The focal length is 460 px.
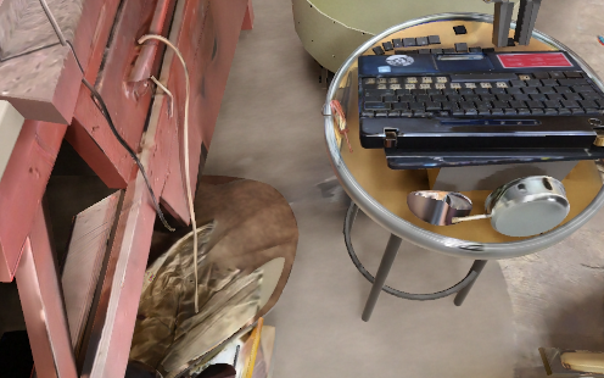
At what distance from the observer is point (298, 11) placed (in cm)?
109.6

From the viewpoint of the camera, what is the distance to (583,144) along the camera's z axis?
18.98 inches

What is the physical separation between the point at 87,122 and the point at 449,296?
0.851 m

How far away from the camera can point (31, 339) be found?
1.421 ft

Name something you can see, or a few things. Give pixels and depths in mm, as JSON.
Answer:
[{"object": "black laptop casing", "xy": [398, 162], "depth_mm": 495}]

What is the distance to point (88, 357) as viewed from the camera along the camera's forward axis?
0.489m

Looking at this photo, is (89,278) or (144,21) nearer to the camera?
(89,278)

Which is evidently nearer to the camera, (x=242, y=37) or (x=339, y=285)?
(x=339, y=285)

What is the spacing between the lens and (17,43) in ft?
1.213

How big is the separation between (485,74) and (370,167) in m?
0.182

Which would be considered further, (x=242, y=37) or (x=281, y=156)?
(x=242, y=37)

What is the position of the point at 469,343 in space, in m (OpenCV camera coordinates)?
(0.360, 0.331, 0.997)

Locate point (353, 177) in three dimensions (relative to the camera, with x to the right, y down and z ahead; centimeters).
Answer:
(6.5, -1.4, 58.5)

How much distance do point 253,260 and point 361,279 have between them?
0.271 metres

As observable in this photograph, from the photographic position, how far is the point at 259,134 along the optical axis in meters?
1.283

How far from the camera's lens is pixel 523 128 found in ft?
1.599

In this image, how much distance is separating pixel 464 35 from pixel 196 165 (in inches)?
18.16

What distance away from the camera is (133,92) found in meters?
0.591
